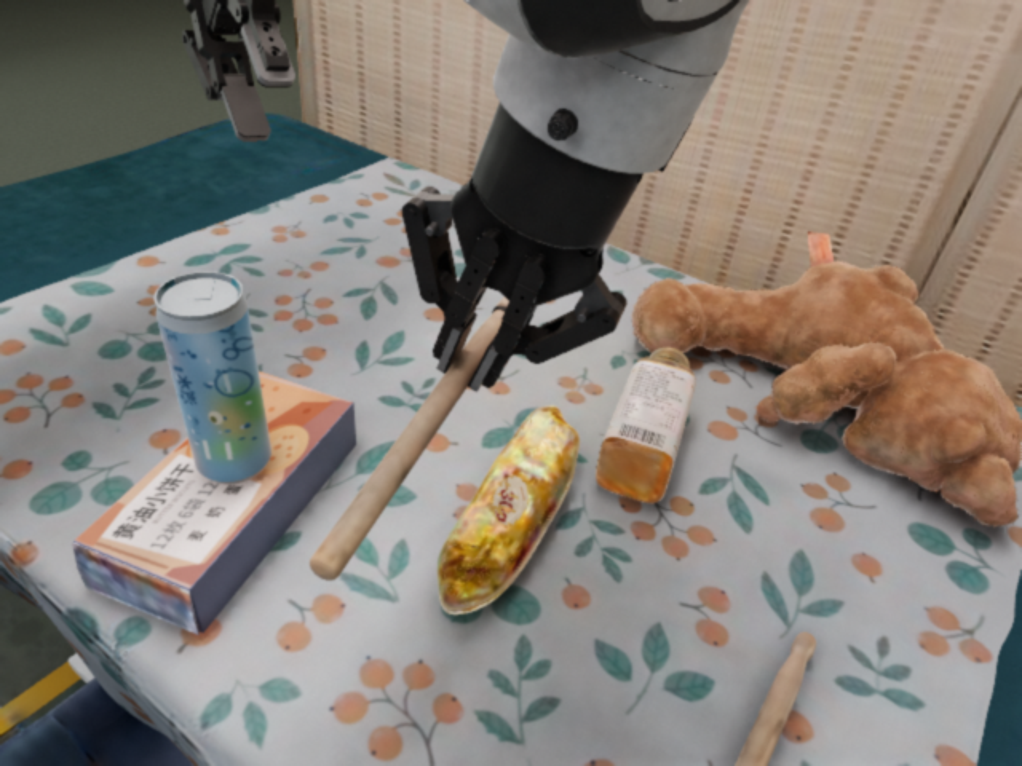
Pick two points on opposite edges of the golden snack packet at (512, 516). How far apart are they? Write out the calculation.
Actual span ≈ 5.9 cm
Edge pixels: (476, 493), (542, 535)
Span in the image = sqrt((542 - 476)^2 + (535 - 493)^2) = 78 px
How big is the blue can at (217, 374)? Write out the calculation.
Actual span ≈ 15.1 cm
Edge pixels: (192, 272), (244, 481)
Span in the image = sqrt((244 - 192)^2 + (481 - 272)^2) = 215 px
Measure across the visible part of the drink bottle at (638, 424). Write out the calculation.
Actual span ≈ 5.7 cm
Edge pixels: (613, 417), (681, 438)
Span in the image = sqrt((681 - 613)^2 + (438 - 417)^2) = 71 px
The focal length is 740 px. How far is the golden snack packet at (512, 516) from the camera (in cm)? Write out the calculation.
Distance = focal length * actual span / span in the image = 740 * 5.9 / 78 = 56.0 cm
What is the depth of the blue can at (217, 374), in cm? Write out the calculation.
Distance = focal length * actual span / span in the image = 740 * 15.1 / 215 = 52.0 cm
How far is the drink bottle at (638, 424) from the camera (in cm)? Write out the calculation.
Distance = focal length * actual span / span in the image = 740 * 5.7 / 71 = 59.4 cm
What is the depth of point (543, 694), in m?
0.479
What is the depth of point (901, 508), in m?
0.637
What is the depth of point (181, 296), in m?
0.457
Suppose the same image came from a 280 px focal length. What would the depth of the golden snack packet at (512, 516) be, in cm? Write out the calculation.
Distance = focal length * actual span / span in the image = 280 * 5.9 / 78 = 21.2 cm
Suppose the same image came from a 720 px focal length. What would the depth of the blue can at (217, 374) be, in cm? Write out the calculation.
Distance = focal length * actual span / span in the image = 720 * 15.1 / 215 = 50.6 cm
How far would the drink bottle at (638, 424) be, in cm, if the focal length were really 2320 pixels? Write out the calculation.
Distance = focal length * actual span / span in the image = 2320 * 5.7 / 71 = 186.3 cm
